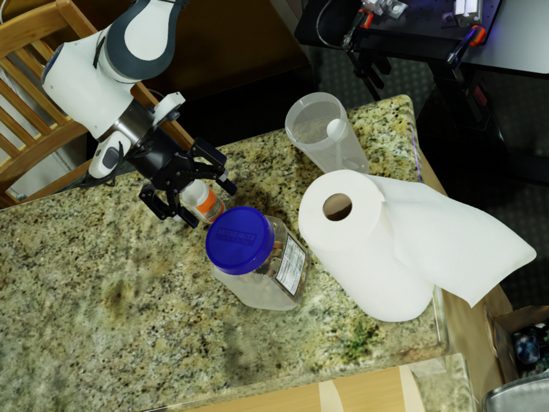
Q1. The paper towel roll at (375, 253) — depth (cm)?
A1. ~164 centimetres

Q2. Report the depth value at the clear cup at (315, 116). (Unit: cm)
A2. ~192 centimetres

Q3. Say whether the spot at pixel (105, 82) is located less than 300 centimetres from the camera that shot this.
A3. yep

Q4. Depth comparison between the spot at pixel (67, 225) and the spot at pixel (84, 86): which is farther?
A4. the spot at pixel (67, 225)

